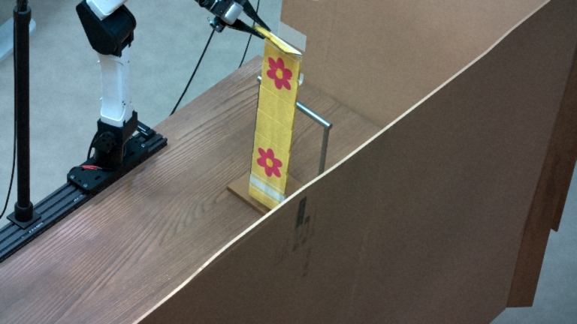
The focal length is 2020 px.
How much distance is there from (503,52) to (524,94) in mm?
227

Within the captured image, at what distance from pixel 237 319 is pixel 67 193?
1.045 meters

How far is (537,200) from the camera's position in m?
4.379

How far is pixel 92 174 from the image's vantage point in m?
4.395

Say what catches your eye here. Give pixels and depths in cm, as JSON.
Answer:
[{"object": "towel", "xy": [277, 158], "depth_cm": 426.4}]

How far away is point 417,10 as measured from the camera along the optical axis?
14.401 feet

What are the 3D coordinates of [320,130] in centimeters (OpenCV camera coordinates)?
(7.3, -7.3, 462.7)

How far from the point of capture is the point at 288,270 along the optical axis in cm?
348.8

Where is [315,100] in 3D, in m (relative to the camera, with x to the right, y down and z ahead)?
(0.064, -0.143, 4.702)

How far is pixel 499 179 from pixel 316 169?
54.9 cm

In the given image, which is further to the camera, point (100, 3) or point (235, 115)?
point (235, 115)

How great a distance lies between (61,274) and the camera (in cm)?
421.7

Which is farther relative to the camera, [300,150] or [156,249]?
[300,150]

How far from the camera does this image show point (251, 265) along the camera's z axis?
3.352 metres

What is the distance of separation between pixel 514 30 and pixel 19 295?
3.867ft

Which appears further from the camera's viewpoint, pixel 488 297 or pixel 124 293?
pixel 488 297

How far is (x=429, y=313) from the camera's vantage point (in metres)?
4.220

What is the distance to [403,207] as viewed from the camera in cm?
376.3
